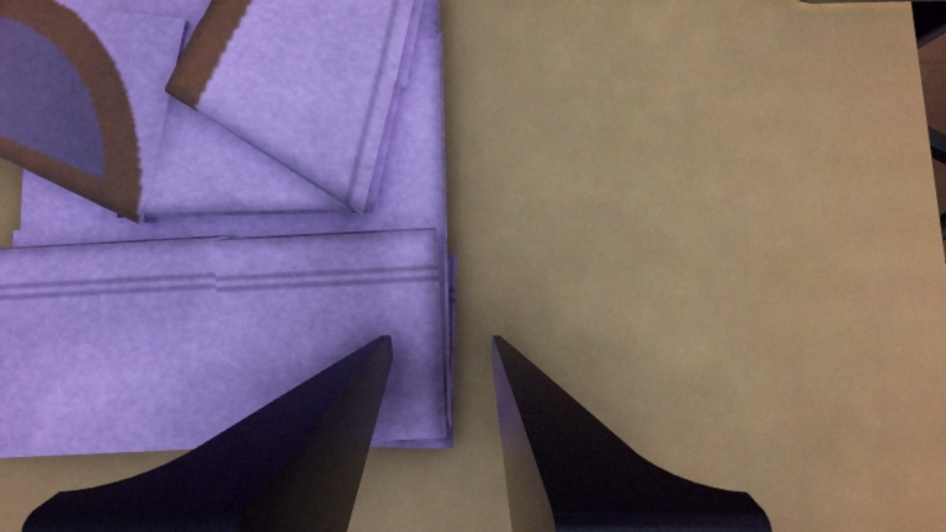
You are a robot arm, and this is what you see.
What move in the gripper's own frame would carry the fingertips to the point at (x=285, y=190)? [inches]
The move that takes the tool tip to the point at (x=285, y=190), in its own frame, is 2.3 inches left, 1.8 inches up and 1.2 inches forward.

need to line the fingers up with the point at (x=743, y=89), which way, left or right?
Relative to the end effector, the point at (x=743, y=89) falls on the right.

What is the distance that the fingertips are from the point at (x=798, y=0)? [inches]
Right now, the point at (x=798, y=0) is 8.4 inches from the gripper tips.

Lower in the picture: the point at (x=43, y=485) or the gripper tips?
In the picture, the point at (x=43, y=485) appears lower than the gripper tips.

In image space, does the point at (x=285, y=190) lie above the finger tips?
Yes.

